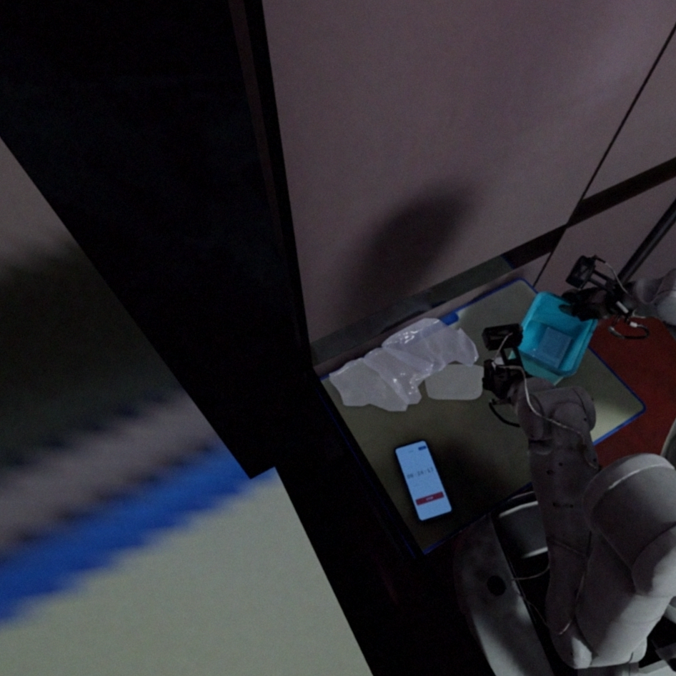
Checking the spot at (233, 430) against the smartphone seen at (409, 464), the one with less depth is the smartphone seen at (409, 464).
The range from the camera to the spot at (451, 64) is 638 mm.
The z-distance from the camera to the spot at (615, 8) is 703 mm.
